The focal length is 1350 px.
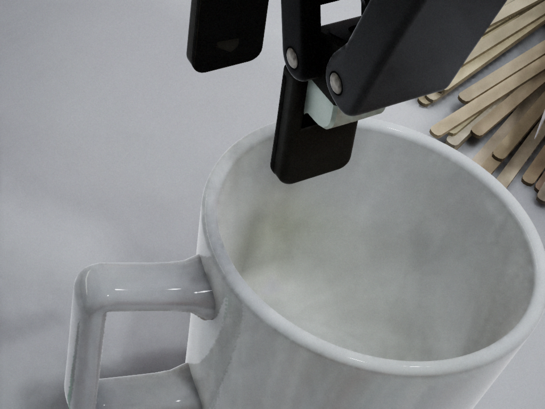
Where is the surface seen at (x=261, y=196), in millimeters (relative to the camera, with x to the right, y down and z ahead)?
(-3, -2, 388)

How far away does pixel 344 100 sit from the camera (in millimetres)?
300

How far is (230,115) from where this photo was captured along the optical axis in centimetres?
50.0

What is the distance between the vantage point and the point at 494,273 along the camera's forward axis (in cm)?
38.1

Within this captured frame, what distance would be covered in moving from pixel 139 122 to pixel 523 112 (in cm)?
14.9

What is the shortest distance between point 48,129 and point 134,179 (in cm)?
3.7

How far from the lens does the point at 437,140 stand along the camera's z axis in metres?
0.388

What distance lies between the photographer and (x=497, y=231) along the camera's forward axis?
0.380m

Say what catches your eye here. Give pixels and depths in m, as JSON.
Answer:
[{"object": "stir stick", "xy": [508, 144], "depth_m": 0.503}]

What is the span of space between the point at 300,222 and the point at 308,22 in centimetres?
11.0

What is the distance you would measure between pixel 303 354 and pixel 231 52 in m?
0.097

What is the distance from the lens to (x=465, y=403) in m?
0.348

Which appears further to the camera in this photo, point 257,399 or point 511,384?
point 511,384

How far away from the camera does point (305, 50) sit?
310 millimetres

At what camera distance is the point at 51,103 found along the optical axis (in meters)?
0.491

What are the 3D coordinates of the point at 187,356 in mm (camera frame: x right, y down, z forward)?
(-24, 43, 385)

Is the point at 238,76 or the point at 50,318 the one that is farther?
the point at 238,76

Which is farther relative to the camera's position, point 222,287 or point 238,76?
point 238,76
